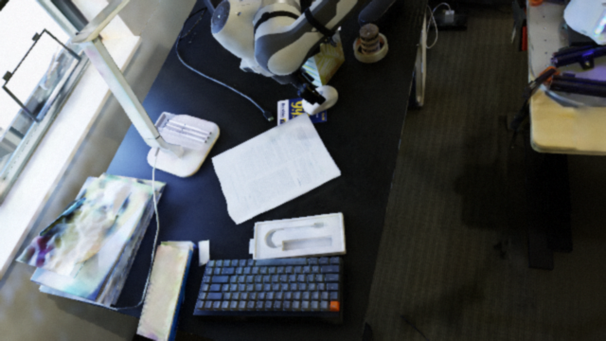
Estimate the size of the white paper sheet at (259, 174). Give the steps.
Actual size ≈ 27.8 cm
Endpoints: (223, 192), (322, 144)
Size in pixels = √((322 - 223)² + (192 - 144)²) = 110 px
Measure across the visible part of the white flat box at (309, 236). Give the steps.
Actual size ≈ 22.4 cm
Endpoints: (250, 242), (344, 233)
Size in pixels = √((344 - 250)² + (242 - 233)²) = 94 px
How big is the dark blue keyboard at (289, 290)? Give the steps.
Actual size ≈ 30.8 cm
Endpoints: (200, 290), (342, 290)
Size in pixels = 342 - 200 = 142 px
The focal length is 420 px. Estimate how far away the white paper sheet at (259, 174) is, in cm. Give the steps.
Depth = focal length · actual size / size in pixels = 420 · 27.8 / 110 = 106.1 cm
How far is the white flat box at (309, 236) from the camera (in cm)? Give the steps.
Depth = focal length · actual size / size in pixels = 420 · 22.4 / 94 = 100.1 cm
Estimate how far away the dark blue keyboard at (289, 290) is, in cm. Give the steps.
Depth = focal length · actual size / size in pixels = 420 · 30.8 / 142 = 91.1 cm
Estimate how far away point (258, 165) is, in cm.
108.8
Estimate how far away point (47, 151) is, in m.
1.241
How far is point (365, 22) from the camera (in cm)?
119.6
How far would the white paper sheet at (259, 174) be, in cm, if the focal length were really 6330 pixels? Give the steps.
Depth = focal length · actual size / size in pixels = 6330 · 27.8 / 110 = 1599.8 cm
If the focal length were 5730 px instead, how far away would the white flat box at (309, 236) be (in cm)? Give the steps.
Depth = focal length · actual size / size in pixels = 5730 · 22.4 / 94 = 1365.4 cm
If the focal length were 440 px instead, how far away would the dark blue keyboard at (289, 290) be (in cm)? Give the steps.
Depth = focal length · actual size / size in pixels = 440 · 30.8 / 142 = 95.4 cm
